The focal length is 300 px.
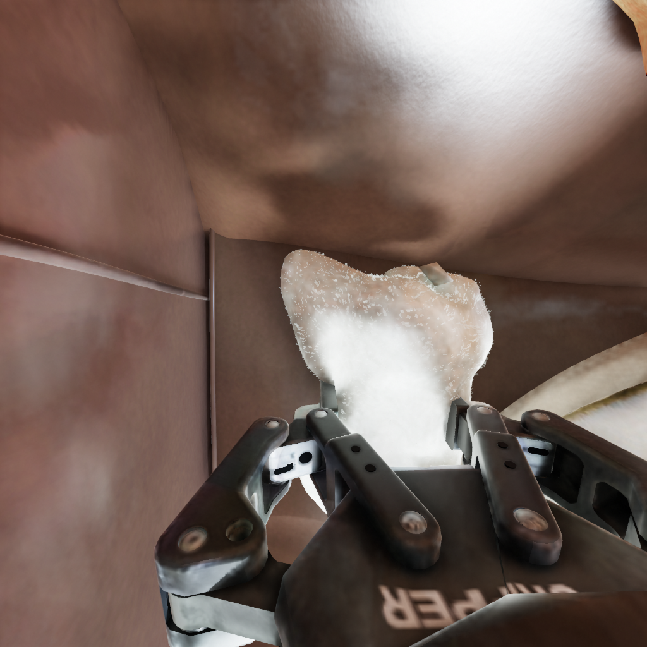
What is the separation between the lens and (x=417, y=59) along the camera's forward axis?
0.12 meters

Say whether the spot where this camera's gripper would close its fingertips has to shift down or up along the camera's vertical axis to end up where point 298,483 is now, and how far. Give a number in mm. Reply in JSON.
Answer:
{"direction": "down", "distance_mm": 84}

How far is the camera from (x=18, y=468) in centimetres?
7.0

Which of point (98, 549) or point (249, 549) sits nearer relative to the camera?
point (249, 549)

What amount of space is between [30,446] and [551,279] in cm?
34.2

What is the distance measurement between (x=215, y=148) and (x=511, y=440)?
185 millimetres

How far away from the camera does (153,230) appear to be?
0.13 metres

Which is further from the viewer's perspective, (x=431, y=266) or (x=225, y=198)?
(x=225, y=198)

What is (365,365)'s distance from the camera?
5.36 inches

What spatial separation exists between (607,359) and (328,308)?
15.3cm

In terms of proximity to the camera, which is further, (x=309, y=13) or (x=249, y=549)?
(x=309, y=13)

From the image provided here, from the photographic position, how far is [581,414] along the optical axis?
0.15 meters

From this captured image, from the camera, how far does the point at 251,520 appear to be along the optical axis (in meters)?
0.07

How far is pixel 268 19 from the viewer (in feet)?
0.37

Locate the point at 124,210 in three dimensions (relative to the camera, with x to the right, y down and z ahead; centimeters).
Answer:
(-7.2, -4.1, 11.0)

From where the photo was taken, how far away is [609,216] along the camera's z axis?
7.19 inches

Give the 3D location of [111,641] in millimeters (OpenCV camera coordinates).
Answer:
(-70, 105, 100)

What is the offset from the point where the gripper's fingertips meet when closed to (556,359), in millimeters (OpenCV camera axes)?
(169, -7, 90)

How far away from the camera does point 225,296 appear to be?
0.24 meters

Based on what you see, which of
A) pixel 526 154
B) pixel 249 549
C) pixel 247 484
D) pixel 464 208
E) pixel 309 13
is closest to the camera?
pixel 249 549

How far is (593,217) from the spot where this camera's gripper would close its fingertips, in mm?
168

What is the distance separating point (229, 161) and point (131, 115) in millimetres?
54

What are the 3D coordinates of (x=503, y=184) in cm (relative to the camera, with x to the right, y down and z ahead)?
(9.8, -7.5, 16.5)

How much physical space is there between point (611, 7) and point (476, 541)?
0.18 metres

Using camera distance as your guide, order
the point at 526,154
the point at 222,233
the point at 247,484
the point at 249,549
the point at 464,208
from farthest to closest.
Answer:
1. the point at 222,233
2. the point at 464,208
3. the point at 526,154
4. the point at 247,484
5. the point at 249,549

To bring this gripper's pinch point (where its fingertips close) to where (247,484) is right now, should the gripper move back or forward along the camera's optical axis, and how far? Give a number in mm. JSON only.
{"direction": "back", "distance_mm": 83}

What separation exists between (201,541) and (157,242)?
0.12 m
